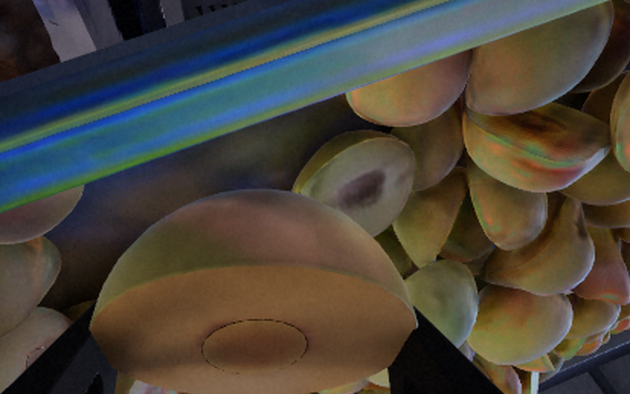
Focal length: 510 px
What depth does the camera see the peach located at 347,318 at?
[a] 6 cm [b] 13 cm [c] 9 cm
c
What's the camera's distance to the spot at 612,90?
[a] 44 cm [b] 29 cm [c] 19 cm
b
depth from camera for the spot at 57,266
[a] 35 cm [b] 22 cm [c] 14 cm
b
how about the spot at 151,213, is it farther than 10 cm from the camera
[a] No [b] Yes
b
